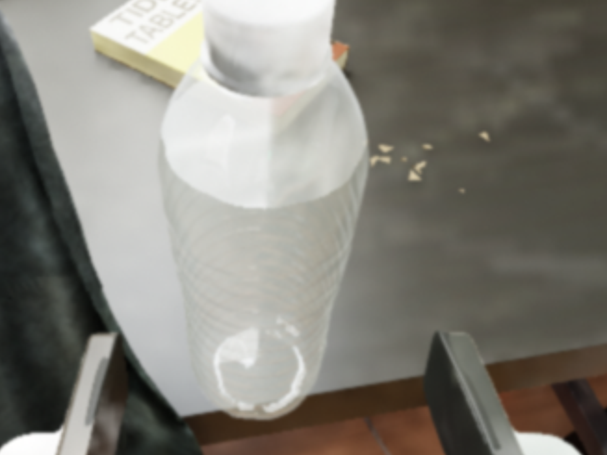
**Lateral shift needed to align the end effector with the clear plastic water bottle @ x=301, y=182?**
6 mm to the right

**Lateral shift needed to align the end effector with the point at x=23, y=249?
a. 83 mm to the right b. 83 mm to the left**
b. 83 mm to the left

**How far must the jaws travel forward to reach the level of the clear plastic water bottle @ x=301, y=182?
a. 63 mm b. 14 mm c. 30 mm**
b. 14 mm

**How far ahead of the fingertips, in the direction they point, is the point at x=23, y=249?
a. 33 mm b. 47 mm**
b. 47 mm

